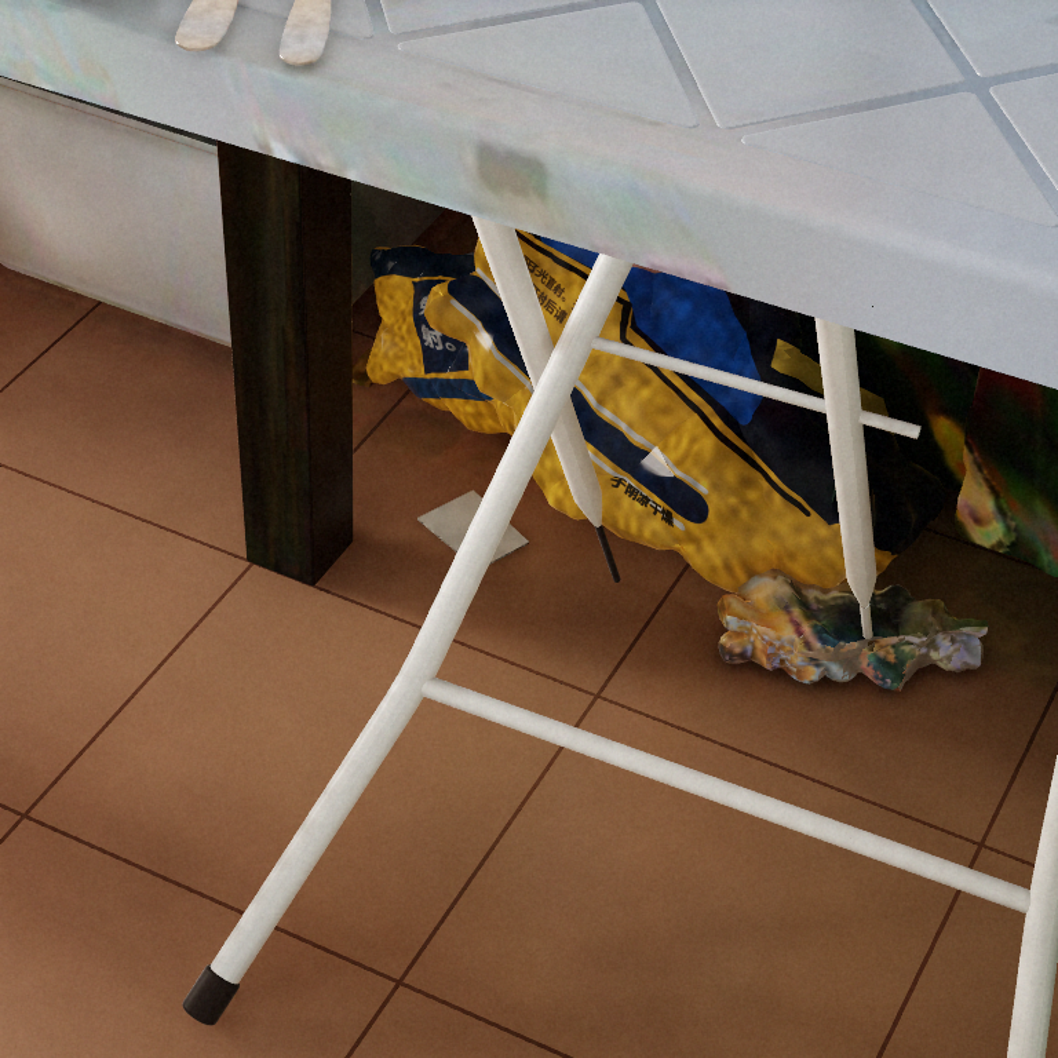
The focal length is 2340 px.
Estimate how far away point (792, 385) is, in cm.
176.5
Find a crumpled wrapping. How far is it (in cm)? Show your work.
Position in the image: (813, 649)
Edge pixels: (719, 616), (983, 651)
Apparent size = sqrt((983 - 719)^2 + (651 - 616)^2) = 266 px
True size: about 20.1 cm
Distance = focal length * true size / apparent size = 2340 * 20.1 / 266 = 176.8 cm
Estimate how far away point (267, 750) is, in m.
1.686
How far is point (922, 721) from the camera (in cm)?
173.1
